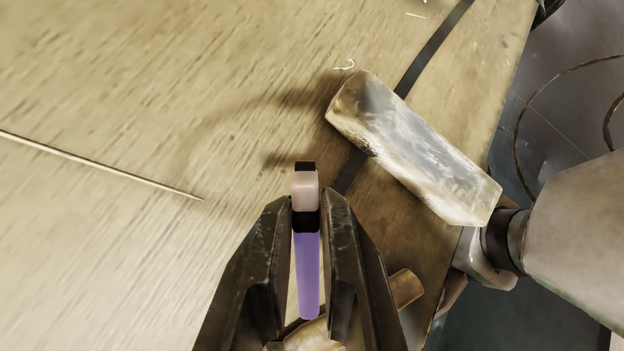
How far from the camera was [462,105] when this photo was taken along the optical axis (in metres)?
0.279

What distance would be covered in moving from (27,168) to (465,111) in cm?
41.5

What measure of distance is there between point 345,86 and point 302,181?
0.138 metres

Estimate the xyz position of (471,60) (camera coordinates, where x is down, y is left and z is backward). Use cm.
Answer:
(-15.3, -21.1, -29.5)

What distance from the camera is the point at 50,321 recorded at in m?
0.145

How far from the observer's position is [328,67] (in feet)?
0.760

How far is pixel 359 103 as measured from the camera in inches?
7.46

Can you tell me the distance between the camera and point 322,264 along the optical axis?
20.1cm

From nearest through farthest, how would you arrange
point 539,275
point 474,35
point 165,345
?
point 165,345
point 539,275
point 474,35

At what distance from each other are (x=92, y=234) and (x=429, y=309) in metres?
0.297

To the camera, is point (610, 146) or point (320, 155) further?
point (610, 146)

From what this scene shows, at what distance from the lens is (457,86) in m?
0.281

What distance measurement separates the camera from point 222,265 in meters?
0.178

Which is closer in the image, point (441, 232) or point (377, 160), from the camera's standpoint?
point (377, 160)

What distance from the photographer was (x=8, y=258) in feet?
0.472

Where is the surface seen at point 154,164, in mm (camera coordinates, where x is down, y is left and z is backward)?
(-9, 124, -175)

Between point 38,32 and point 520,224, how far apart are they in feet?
1.652
